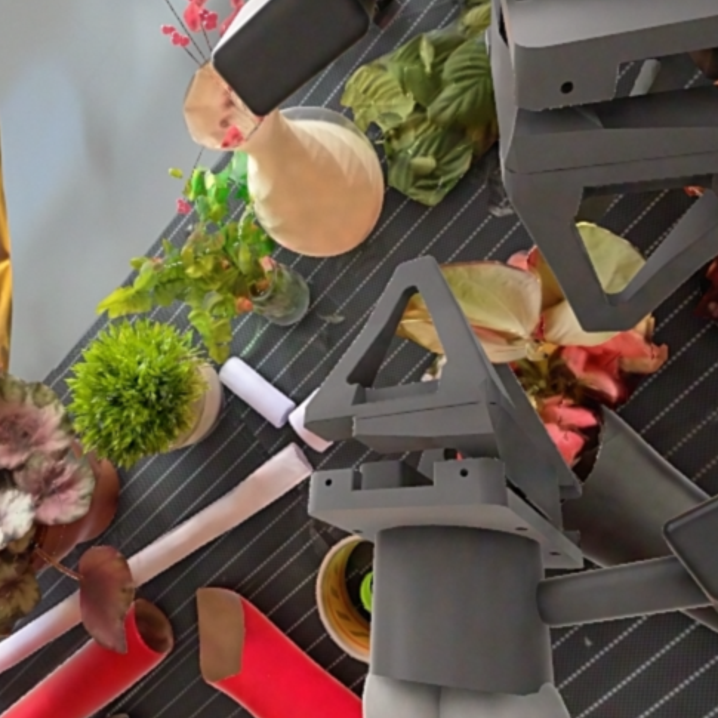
**Question:** I need the actual distance from the vase at pixel [290, 168] to the green plant at pixel [185, 390], not the on-screen one.
1) 185 mm
2) 80 mm
3) 53 mm
4) 122 mm
**Answer:** 1)

**Question:** From where this photo was taken, how far away is the green plant at pixel [185, 390]?
1) 431 mm
2) 97 mm
3) 907 mm
4) 204 mm
**Answer:** 1)

**Question:** Find the distance between the vase at pixel [290, 168] and the camera.
1) 359 mm
2) 208 mm
**Answer:** 1)

**Question:** Depth order question: does pixel [512, 274] come after pixel [484, 150] going away from the camera?
1) Yes
2) No
**Answer:** 2)

**Question:** Give the depth of the long pale paper roll at pixel [185, 542] relative to the camera.
1) 291 mm
2) 107 mm
3) 480 mm
4) 177 mm
**Answer:** 3)

**Question:** Now find how far pixel [210, 703] is from the long pale paper roll at pixel [185, 542].
1) 139 mm
2) 208 mm
3) 460 mm
4) 309 mm
**Answer:** 1)

**Question:** Work out how far pixel [484, 150] is from pixel [261, 526].
1) 102 mm
2) 189 mm
3) 348 mm
**Answer:** 3)

